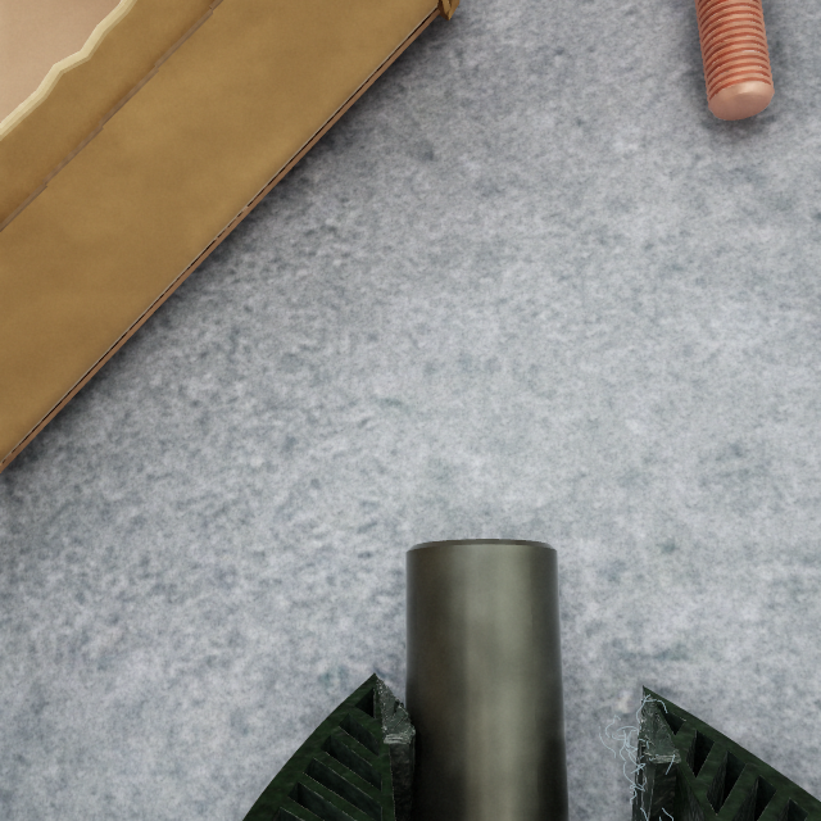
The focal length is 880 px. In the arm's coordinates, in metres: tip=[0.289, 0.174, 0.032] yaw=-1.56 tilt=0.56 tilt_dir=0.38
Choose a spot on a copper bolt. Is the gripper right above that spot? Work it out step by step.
Copper bolt: at (724, 22)
Spot straight below the gripper: (454, 726)
Gap right in the image ~ 0.045 m
Gap up in the image ~ 0.103 m
Image right, in the arm's axes = (cos(yaw), sin(yaw)) = (cos(-1.56), sin(-1.56)) = (0.011, -1.000)
Image up, in the arm's axes = (-sin(yaw), cos(yaw)) = (1.000, 0.011)
Move = gap right * image right + gap up * image up = 0.045 * (0.011, -1.000) + 0.103 * (1.000, 0.011) = (0.103, -0.044) m
Target = tip + move = (0.289, 0.174) + (0.103, -0.044) = (0.392, 0.130) m
Length of the move = sqrt(0.103**2 + (-0.044)**2) = 0.112 m
Lined up (within 0.02 m)? 0.112 >= 0.02, so no
